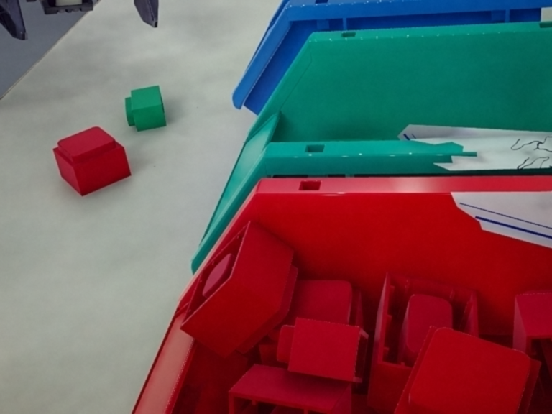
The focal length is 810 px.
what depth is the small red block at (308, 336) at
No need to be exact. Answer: 9 in
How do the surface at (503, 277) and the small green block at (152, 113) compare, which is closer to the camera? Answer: the surface at (503, 277)
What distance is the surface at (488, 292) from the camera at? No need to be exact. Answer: 11 in
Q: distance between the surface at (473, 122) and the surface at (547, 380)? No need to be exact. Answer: 6 in
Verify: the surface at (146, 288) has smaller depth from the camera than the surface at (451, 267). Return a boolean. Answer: false
